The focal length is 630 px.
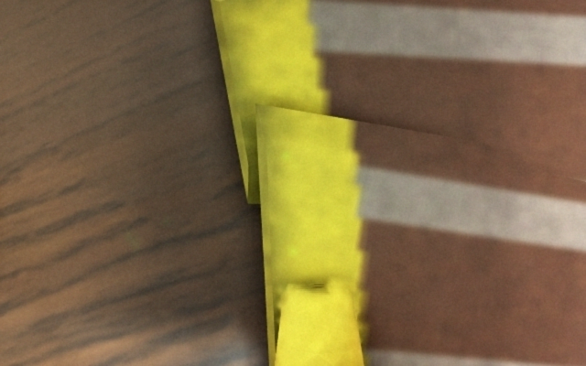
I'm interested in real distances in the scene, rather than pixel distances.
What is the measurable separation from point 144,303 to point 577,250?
0.255 ft

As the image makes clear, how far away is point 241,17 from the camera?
9.4 centimetres

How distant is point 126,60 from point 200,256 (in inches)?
1.54

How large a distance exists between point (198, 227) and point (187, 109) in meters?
0.022

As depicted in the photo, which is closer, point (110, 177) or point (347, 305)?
point (347, 305)

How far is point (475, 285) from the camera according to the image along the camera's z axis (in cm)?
9.8

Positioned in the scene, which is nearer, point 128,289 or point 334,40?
point 334,40

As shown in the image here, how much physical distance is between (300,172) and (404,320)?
1.08 inches

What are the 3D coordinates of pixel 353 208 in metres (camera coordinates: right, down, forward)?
(0.009, 0.004, 0.093)

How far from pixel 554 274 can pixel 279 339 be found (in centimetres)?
4.6

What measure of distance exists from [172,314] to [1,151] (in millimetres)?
46

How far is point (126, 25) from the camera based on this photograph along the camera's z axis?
118 millimetres

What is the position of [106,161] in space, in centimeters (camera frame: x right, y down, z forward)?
(-3.5, -0.4, 12.0)

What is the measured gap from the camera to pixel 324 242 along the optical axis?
0.092m

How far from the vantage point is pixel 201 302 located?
0.394ft

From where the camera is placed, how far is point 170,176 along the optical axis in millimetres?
119

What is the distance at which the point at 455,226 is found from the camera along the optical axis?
0.096 meters

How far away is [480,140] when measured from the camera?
9.9 centimetres

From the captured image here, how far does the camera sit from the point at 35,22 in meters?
0.120

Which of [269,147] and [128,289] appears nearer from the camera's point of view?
[269,147]

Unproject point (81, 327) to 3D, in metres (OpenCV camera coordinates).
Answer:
(-0.041, 0.028, 0.123)
